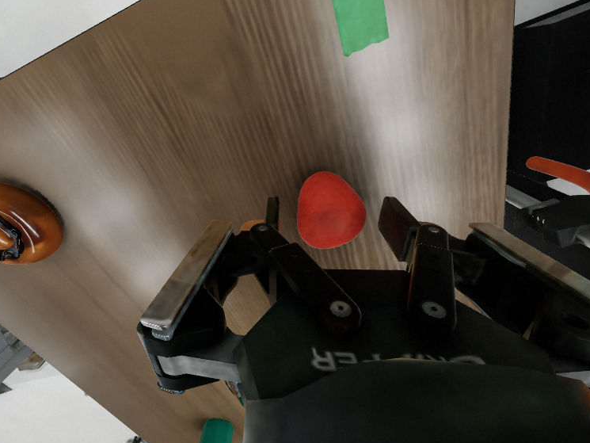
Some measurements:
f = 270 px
What is the lateral distance, with direction, from the gripper tips to the clamp at (586,211)? Tell me briefly.

Maybe 24.2 cm to the right.

How far apart are the fingertips and pixel (468,129)? Answer in a sentence.

It's 9.2 cm.

How much farther forward along the approach axis is the clamp at (586,211) than the fingertips? Tell me briefly.

About 7.0 cm.

What is pixel (432,139)'s position relative to the fingertips, in the tool frame? Answer in a sentence.

Shift 6.0 cm to the right, 4.0 cm up and 1.4 cm forward.

Gripper needs to face pixel (76,85). What's the shift across and up/down? Reply in plain English.

15.1 cm to the left and 6.8 cm up, then it's aligned.

